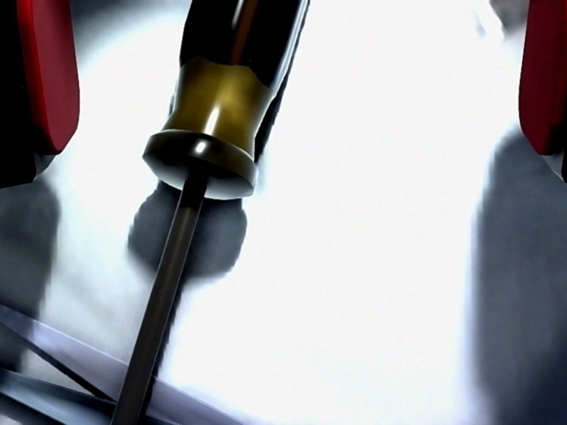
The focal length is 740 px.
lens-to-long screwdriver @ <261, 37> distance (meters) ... 0.17
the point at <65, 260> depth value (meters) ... 0.18
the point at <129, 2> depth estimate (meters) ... 0.20
